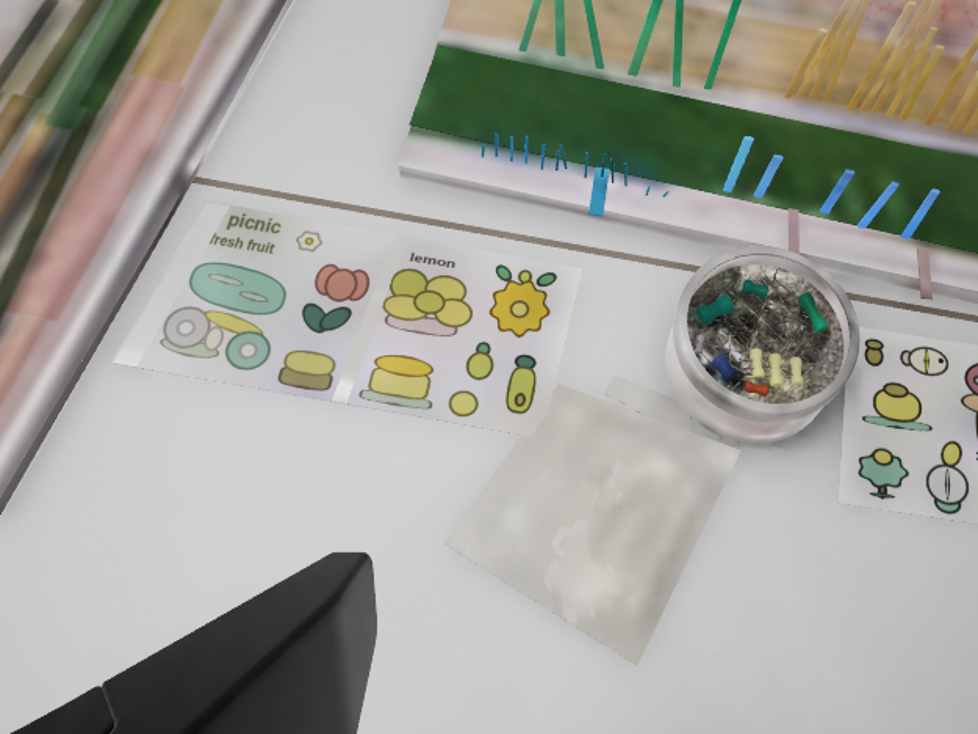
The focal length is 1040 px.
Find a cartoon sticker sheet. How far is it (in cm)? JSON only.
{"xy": [332, 332], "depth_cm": 36.1}
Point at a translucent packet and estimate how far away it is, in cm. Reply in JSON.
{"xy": [645, 481], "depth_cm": 34.5}
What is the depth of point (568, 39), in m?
0.41
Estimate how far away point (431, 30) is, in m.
0.42
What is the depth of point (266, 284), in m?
0.37
